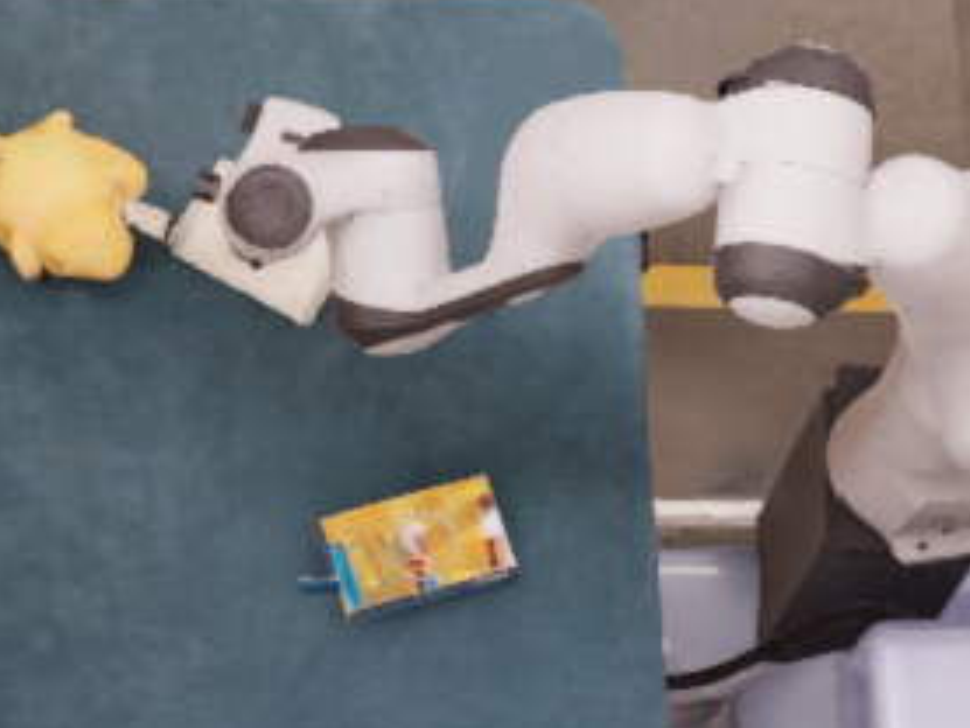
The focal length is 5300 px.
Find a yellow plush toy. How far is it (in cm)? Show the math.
Location: (57, 204)
Edges: (33, 126), (33, 279)
Apparent size = 279 - 126 = 153 px
Actual size: about 13.4 cm
Distance from the camera = focal length * actual size / apparent size = 5300 * 13.4 / 153 = 464.2 cm
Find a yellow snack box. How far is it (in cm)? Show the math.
Location: (369, 575)
Edges: (329, 572), (500, 523)
Apparent size = sqrt((500 - 329)^2 + (572 - 523)^2) = 178 px
Actual size: about 15.3 cm
Distance from the camera = focal length * actual size / apparent size = 5300 * 15.3 / 178 = 455.6 cm
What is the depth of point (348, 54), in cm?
468.5
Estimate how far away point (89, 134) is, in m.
4.617
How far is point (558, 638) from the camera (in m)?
4.505
